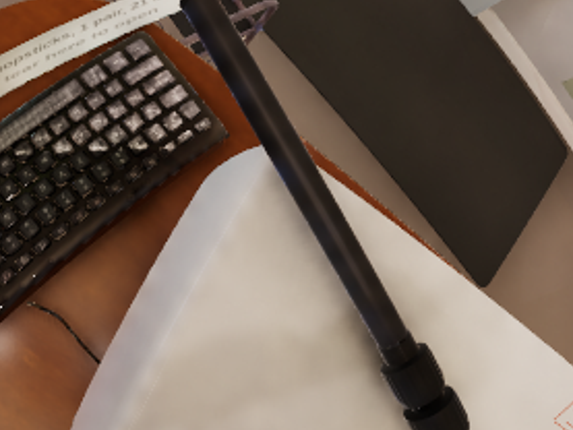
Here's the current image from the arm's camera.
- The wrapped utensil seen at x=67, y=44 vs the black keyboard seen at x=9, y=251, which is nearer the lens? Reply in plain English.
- Of the wrapped utensil seen at x=67, y=44 and the black keyboard seen at x=9, y=251, the lower depth value goes to the black keyboard.
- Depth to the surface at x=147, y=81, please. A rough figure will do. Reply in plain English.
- Judging by eye, the surface at x=147, y=81 is 18 inches from the camera.
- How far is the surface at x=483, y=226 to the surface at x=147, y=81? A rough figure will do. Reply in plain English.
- The distance separating the surface at x=483, y=226 and the surface at x=147, y=81 is roughly 53 inches.
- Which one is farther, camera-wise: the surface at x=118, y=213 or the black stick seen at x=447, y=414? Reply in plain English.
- Between the surface at x=118, y=213 and the black stick seen at x=447, y=414, the object deeper in the scene is the surface at x=118, y=213.
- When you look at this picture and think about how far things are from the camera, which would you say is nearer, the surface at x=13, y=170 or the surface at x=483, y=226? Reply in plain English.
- Between the surface at x=483, y=226 and the surface at x=13, y=170, the nearer to the camera turns out to be the surface at x=13, y=170.
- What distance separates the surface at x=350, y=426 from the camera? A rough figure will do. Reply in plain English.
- In camera coordinates, the surface at x=350, y=426 has a depth of 11 inches.
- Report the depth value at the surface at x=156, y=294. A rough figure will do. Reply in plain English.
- The range from the camera to the surface at x=156, y=294 is 12 inches.
